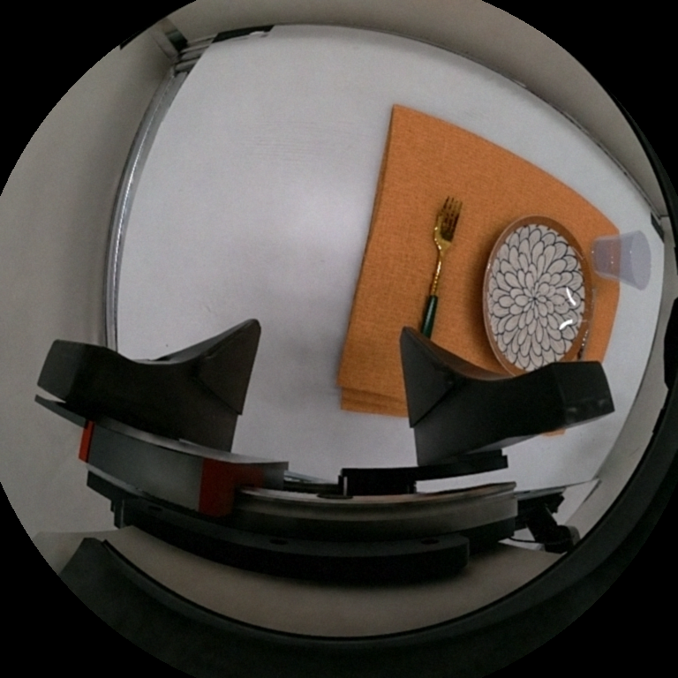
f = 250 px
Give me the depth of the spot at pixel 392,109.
approximately 21.4 cm
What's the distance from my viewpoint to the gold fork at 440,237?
approximately 24.4 cm
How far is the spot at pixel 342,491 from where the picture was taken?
approximately 9.1 cm
